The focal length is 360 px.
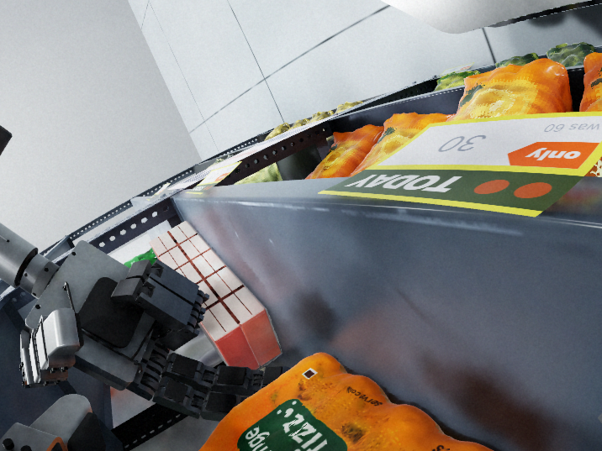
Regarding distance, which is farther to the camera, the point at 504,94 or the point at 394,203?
the point at 504,94

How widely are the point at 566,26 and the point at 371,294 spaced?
863 mm

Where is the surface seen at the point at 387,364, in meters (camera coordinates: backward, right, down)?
(-0.215, 0.056, 0.088)

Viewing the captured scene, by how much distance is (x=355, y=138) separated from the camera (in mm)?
677

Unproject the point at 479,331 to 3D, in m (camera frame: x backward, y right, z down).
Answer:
(-0.129, 0.072, 0.041)

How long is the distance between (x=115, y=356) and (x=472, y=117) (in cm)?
45.6

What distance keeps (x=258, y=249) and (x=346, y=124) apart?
482 mm

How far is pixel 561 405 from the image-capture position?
3.99 inches

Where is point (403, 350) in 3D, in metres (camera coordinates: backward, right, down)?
(-0.189, 0.058, 0.069)

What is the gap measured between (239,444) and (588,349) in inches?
9.08

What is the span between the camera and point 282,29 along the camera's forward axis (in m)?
1.444

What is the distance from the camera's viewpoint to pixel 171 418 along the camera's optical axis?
63.0 cm

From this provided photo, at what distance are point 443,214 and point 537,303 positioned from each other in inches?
1.77

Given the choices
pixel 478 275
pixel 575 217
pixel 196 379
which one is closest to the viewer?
pixel 575 217

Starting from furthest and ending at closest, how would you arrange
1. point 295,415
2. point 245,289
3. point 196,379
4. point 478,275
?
point 245,289, point 196,379, point 295,415, point 478,275

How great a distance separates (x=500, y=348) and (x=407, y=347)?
2.68 inches

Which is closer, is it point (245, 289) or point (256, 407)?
point (256, 407)

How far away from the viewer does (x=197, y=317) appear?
35.0cm

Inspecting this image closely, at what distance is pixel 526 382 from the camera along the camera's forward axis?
11.5 centimetres

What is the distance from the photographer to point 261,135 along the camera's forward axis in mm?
1850

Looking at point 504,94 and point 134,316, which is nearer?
point 134,316

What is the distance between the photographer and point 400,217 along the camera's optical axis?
14.1 centimetres

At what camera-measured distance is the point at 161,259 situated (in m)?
0.497
